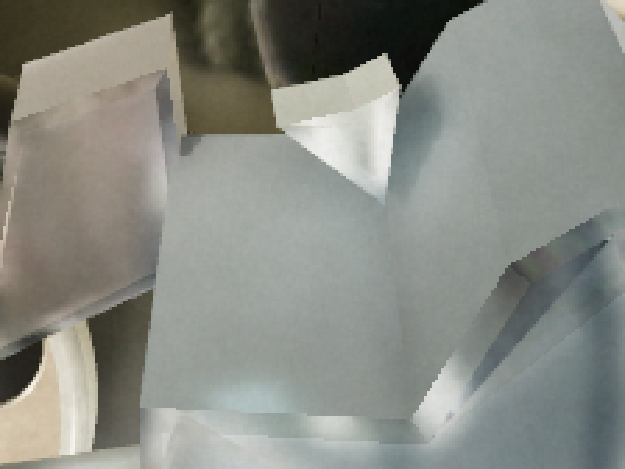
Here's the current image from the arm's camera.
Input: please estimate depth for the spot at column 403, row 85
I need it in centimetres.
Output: That's 45 centimetres.
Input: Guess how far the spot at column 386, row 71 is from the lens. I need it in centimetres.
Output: The camera is 15 centimetres from the spot at column 386, row 71.
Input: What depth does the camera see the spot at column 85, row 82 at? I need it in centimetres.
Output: The depth is 17 centimetres.
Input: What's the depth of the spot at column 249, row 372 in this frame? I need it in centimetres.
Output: 13 centimetres.
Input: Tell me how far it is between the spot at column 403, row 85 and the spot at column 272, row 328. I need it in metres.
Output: Approximately 0.31 metres.
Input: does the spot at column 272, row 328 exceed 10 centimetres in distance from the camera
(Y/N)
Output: Y
